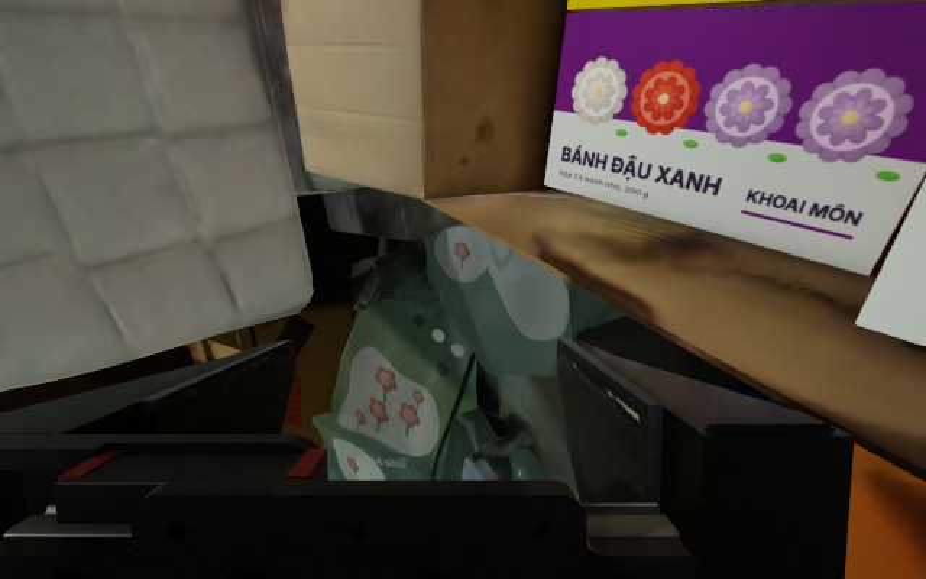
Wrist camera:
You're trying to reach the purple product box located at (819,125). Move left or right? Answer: right
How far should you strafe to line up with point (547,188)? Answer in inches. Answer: 3.7 in right
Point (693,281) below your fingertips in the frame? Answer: no
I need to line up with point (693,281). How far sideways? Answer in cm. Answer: 14.5 cm right
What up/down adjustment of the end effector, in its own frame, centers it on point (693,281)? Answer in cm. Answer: 2.5 cm up
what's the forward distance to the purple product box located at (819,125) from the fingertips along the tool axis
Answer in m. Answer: ~0.111 m
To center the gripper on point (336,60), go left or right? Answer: left
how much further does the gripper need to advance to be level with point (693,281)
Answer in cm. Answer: ~10.9 cm
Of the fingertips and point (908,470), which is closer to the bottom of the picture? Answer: point (908,470)
